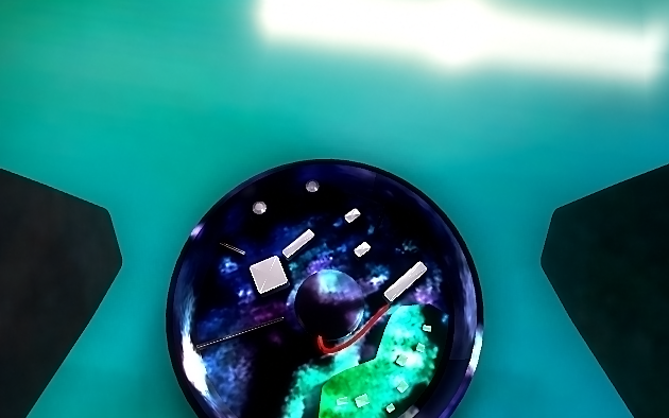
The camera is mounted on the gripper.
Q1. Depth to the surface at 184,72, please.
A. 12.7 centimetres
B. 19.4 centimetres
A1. A. 12.7 centimetres

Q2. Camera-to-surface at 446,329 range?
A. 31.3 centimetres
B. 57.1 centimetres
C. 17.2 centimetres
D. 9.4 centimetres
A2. D. 9.4 centimetres

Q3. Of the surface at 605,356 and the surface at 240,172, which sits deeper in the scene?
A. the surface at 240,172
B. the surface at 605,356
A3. A. the surface at 240,172

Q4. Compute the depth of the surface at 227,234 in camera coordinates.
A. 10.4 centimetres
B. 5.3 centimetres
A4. A. 10.4 centimetres

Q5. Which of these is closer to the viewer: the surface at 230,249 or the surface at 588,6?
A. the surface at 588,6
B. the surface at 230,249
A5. B. the surface at 230,249

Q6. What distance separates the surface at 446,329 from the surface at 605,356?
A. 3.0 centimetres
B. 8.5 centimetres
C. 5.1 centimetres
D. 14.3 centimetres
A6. A. 3.0 centimetres

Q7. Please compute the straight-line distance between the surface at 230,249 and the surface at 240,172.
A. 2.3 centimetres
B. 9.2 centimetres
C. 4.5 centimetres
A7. A. 2.3 centimetres

